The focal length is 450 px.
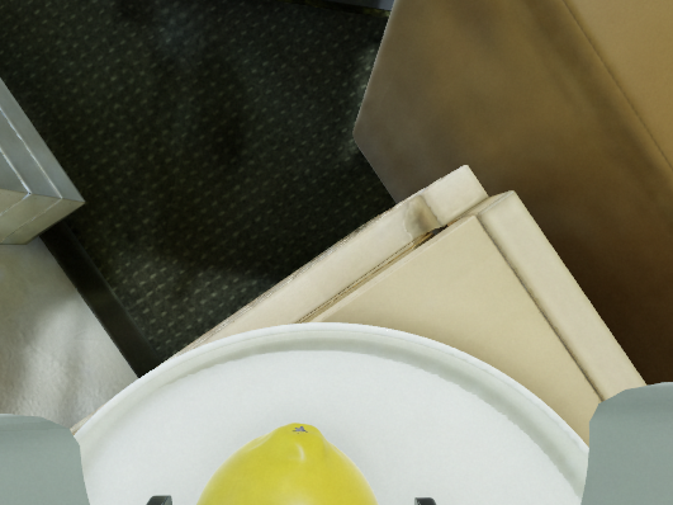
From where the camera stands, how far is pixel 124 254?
0.898m

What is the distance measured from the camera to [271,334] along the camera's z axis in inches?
6.89

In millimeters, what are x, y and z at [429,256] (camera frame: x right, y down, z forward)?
(40, 2, 198)

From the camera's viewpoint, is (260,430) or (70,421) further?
(70,421)

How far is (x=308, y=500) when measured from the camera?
137mm

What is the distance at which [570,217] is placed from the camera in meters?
0.335

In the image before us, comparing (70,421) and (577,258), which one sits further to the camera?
(70,421)

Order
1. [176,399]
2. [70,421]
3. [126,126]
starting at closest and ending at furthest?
[176,399] → [70,421] → [126,126]

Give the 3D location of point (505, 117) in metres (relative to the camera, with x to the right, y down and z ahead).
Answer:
(0.121, -0.097, 0.331)

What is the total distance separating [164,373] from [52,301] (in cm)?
66.1

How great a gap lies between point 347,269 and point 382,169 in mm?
577

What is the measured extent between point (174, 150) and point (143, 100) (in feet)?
0.382

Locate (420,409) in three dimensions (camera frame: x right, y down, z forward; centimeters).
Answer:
(3.5, 6.6, 19.1)

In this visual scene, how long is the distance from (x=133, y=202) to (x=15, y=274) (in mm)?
279

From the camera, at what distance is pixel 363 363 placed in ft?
0.624

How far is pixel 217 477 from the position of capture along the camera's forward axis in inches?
5.95

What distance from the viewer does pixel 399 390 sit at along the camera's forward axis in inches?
7.51

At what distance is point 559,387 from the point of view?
200mm

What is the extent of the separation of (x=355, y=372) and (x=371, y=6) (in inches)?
32.68

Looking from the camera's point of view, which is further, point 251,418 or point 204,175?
point 204,175

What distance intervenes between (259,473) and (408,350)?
78 millimetres

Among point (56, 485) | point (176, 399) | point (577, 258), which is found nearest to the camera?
point (56, 485)

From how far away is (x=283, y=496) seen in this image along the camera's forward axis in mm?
137
